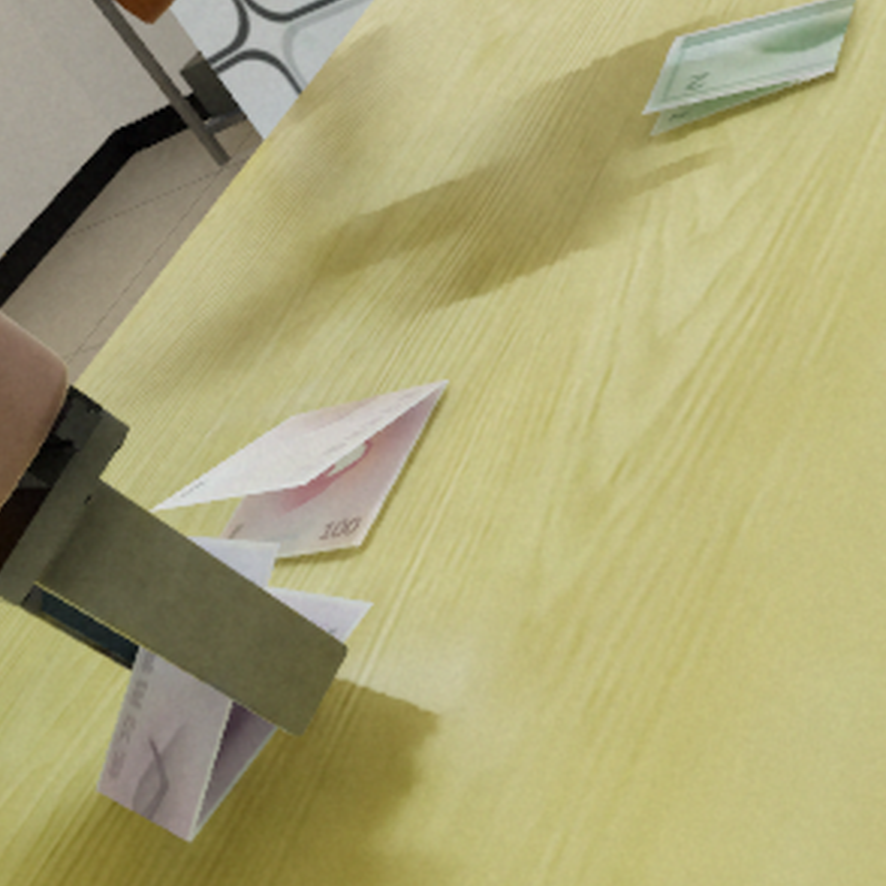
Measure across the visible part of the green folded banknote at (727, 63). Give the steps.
Real span ≈ 7.1 cm
Edge pixels: (651, 91), (849, 20)
Span in the image = sqrt((849 - 651)^2 + (91 - 20)^2) = 210 px
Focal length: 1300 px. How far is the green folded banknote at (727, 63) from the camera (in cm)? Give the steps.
Distance from the camera = focal length * real span / span in the image = 1300 * 7.1 / 210 = 44.0 cm
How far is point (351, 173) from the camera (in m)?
0.631
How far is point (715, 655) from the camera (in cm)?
28.0
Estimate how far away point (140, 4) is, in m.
0.703
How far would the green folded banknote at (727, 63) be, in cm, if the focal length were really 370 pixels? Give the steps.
Distance from the camera = focal length * real span / span in the image = 370 * 7.1 / 210 = 12.5 cm
